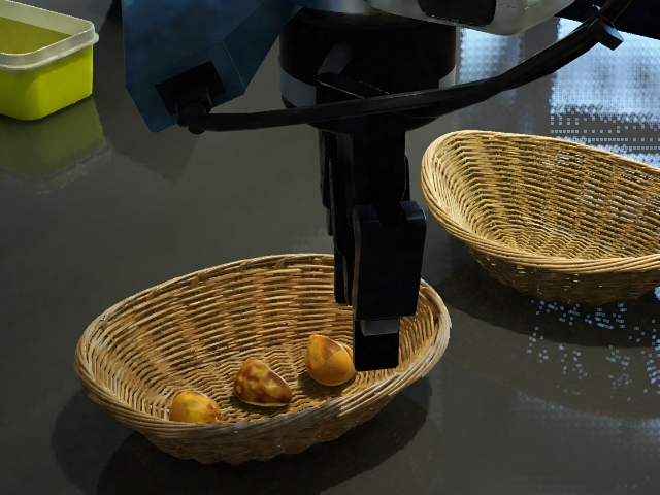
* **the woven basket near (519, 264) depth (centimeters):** 71.9
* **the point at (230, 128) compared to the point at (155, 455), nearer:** point at (230, 128)
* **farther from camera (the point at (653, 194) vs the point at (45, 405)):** point at (653, 194)
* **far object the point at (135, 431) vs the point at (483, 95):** point at (135, 431)
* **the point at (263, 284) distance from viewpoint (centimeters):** 71.5
